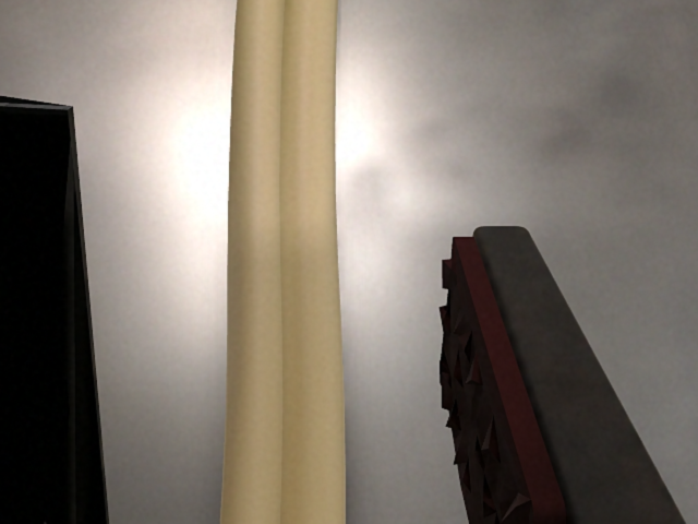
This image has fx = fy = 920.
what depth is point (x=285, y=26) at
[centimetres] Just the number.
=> 18.0
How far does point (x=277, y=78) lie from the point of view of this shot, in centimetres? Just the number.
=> 17.5
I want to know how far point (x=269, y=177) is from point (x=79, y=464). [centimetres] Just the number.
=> 14.6
